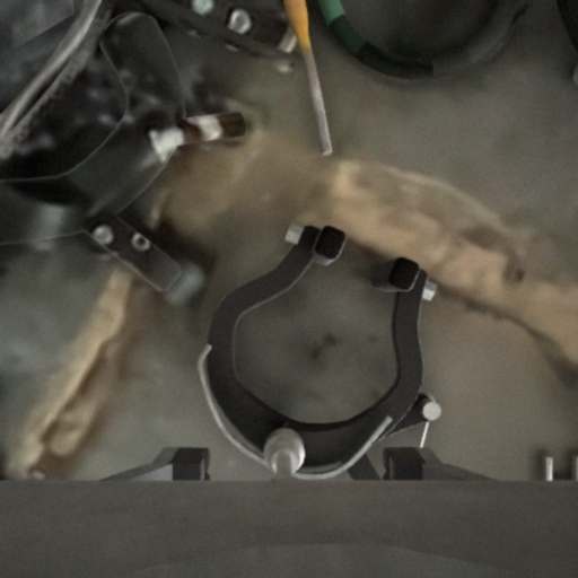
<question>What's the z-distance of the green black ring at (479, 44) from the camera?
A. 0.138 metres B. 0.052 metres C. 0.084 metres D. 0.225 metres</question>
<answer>D</answer>
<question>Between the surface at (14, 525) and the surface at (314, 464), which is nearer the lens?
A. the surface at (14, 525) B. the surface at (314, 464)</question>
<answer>A</answer>
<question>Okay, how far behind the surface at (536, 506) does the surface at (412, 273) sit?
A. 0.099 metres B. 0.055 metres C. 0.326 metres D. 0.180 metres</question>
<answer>A</answer>
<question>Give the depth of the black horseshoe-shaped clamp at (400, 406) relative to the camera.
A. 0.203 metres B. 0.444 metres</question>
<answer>A</answer>
